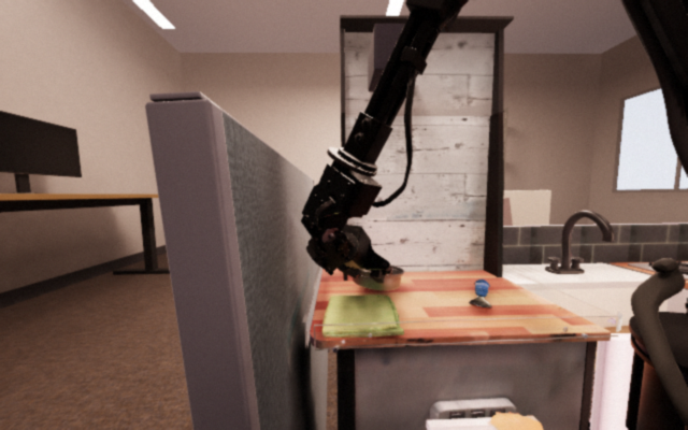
Quick one: depth of the spoon at x=483, y=285 in mm?
413
Quick one: depth of the spot at pixel x=176, y=429 in mm?
704
Quick one: depth of the spot at pixel x=186, y=347 in mm?
157
